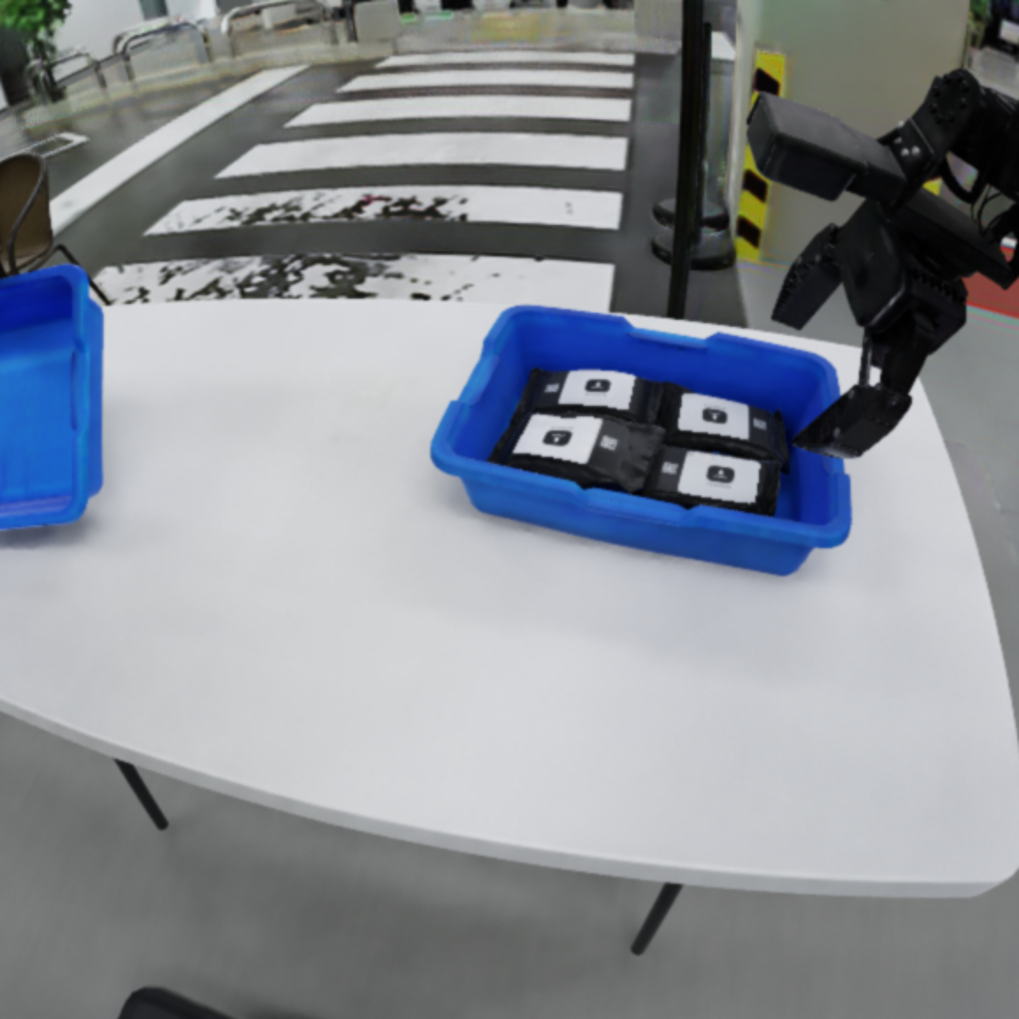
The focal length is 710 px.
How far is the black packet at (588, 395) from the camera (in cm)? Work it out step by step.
True size ≈ 12.9 cm
Endpoints: (522, 395), (660, 397)
Size in pixels = √((660 - 522)² + (397 - 395)²) = 138 px
Distance = focal length × true size / size in pixels = 710 × 12.9 / 138 = 66.4 cm
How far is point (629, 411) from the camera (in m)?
0.588
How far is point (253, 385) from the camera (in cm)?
74.7
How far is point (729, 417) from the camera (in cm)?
58.0
